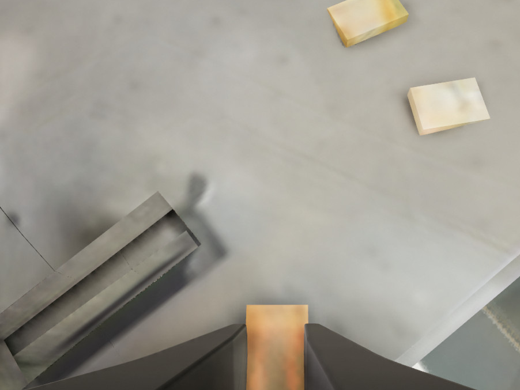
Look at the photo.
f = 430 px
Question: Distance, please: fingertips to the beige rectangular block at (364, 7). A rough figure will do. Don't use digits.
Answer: Nine centimetres

